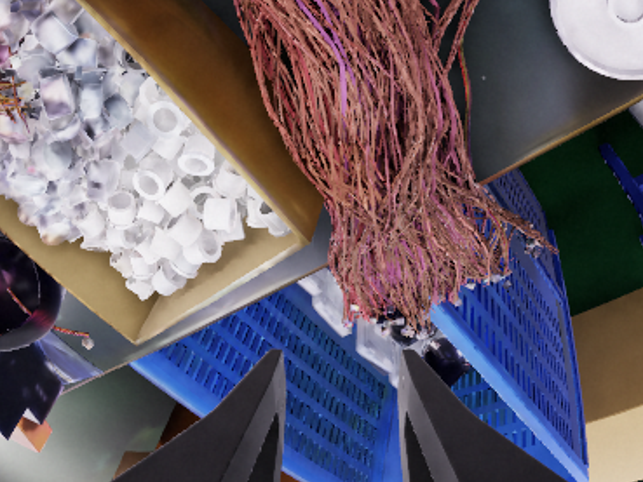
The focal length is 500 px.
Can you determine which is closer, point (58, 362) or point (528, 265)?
point (58, 362)

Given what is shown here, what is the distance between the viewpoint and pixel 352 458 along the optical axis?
951 mm

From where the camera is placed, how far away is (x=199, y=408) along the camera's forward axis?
2.427 ft

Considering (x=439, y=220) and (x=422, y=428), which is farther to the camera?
(x=439, y=220)

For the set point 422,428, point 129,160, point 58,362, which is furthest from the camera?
point 58,362

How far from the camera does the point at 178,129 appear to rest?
0.900 feet

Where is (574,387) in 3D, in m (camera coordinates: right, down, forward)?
(0.464, 0.272, 0.816)

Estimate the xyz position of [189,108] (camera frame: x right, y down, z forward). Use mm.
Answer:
(-67, -67, 242)

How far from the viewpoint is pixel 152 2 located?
0.257m

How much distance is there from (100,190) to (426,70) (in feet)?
0.713

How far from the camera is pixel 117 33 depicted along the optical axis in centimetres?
22.3

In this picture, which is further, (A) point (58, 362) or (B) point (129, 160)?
(A) point (58, 362)

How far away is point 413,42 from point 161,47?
0.140m

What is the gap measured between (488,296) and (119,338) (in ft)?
1.578

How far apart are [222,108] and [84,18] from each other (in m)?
0.099

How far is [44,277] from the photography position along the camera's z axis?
15.02 inches

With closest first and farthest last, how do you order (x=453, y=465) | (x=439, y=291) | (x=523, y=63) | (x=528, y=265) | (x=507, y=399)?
(x=453, y=465) < (x=523, y=63) < (x=439, y=291) < (x=507, y=399) < (x=528, y=265)

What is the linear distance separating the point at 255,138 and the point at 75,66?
11.2 cm

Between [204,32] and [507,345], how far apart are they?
0.531 metres

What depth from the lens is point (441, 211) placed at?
0.355 meters

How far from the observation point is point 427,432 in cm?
7.8

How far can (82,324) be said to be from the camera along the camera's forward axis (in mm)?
600

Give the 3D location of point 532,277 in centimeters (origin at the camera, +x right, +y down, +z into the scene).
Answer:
(38.0, 6.7, 84.8)
